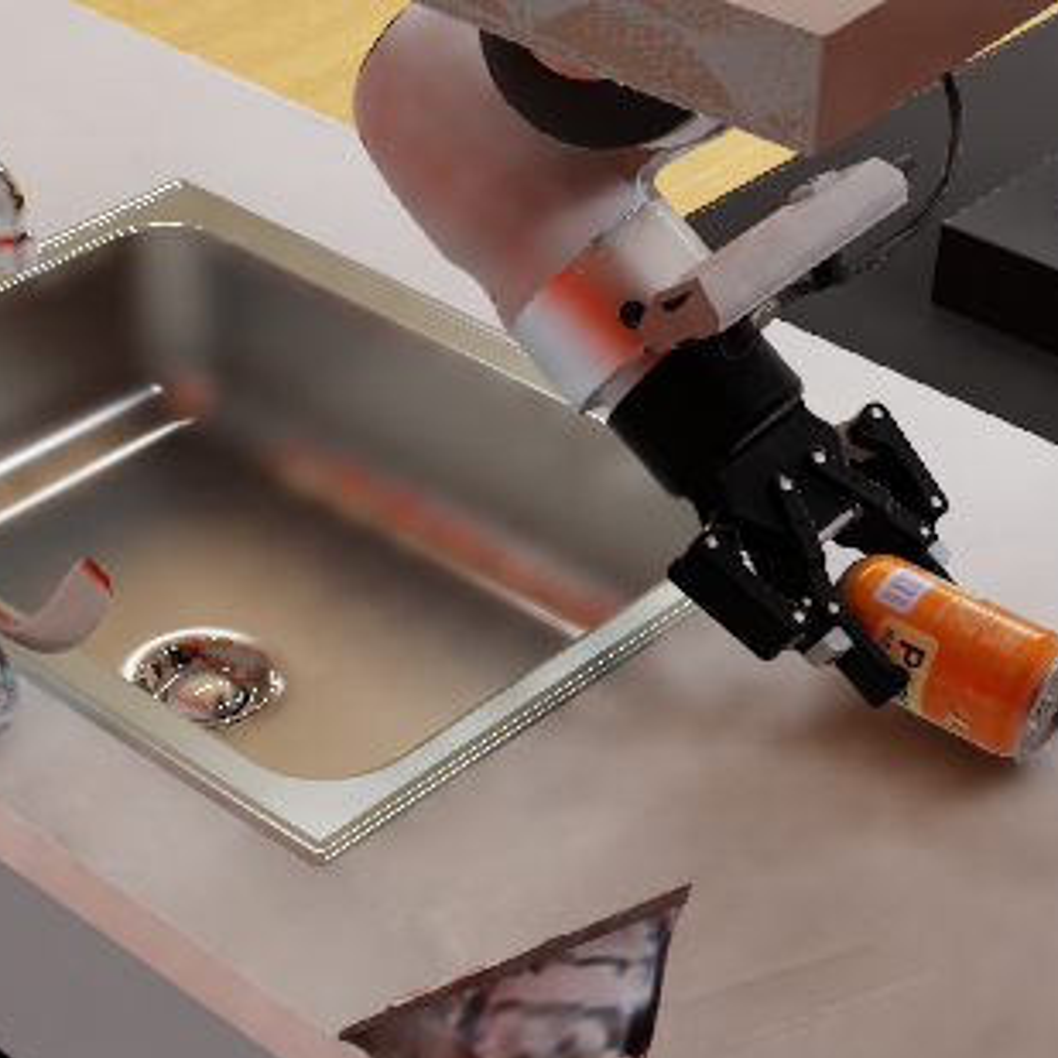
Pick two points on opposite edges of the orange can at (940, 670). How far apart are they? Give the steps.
True size ≈ 5.5 cm
Opposite edges: (918, 715), (978, 595)
Size in pixels = √((978 − 918)² + (715 − 595)²) = 134 px
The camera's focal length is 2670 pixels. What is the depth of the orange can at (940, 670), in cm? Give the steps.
Distance = focal length × true size / size in pixels = 2670 × 5.5 / 134 = 109.6 cm
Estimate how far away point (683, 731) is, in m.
1.140
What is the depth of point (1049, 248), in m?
1.468
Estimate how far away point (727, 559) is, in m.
1.094
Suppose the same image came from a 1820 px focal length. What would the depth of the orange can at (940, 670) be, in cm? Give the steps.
Distance = focal length × true size / size in pixels = 1820 × 5.5 / 134 = 74.7 cm
